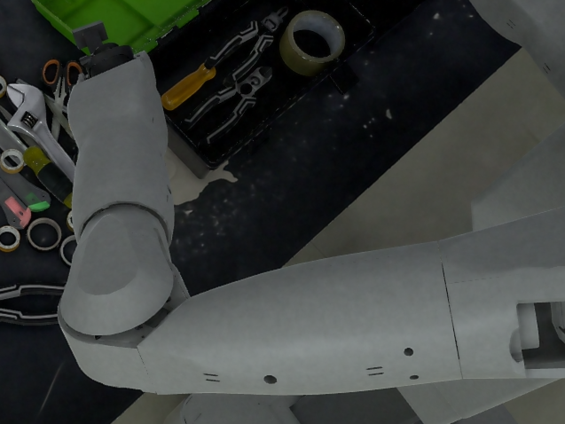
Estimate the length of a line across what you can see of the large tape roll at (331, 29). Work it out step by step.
Real size: about 10.5 cm
Edge pixels: (295, 71), (329, 15)
Size in the image = sqrt((329 - 295)^2 + (71 - 15)^2) = 66 px
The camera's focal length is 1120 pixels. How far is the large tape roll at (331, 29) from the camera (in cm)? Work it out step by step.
Depth = focal length * real size / size in the image = 1120 * 10.5 / 66 = 178.2 cm
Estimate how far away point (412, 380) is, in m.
0.90
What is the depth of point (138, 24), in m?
1.74
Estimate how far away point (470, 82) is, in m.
1.83
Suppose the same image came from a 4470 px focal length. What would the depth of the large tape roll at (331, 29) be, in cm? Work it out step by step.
Depth = focal length * real size / size in the image = 4470 * 10.5 / 66 = 711.1 cm
